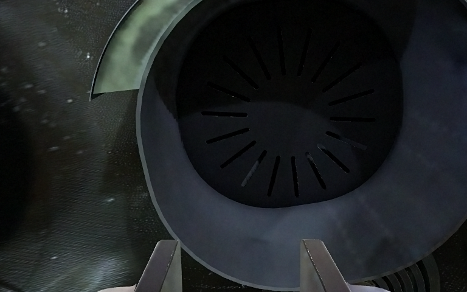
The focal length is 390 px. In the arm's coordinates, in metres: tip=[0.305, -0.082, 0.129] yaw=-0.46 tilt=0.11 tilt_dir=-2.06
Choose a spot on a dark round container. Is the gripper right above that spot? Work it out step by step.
Dark round container: pixel (290, 131)
Spot straight below the gripper: (236, 125)
Error right in the picture ≈ 0.046 m
Error up in the picture ≈ -0.005 m
Picture right, in the arm's axes = (cos(yaw), sin(yaw)) = (cos(-0.46), sin(-0.46)) = (0.896, -0.444)
Picture up, in the arm's axes = (-sin(yaw), cos(yaw)) = (0.444, 0.896)
Move = error right * picture right + error up * picture up = 0.046 * (0.896, -0.444) + (-0.005) * (0.444, 0.896) = (0.039, -0.025) m
New position = tip + move = (0.305, -0.082) + (0.039, -0.025) = (0.344, -0.107) m
Distance to move = sqrt(0.039^2 + (-0.025)^2) = 0.046 m
Lined up (within 0.02 m)? 0.046 >= 0.02, so no
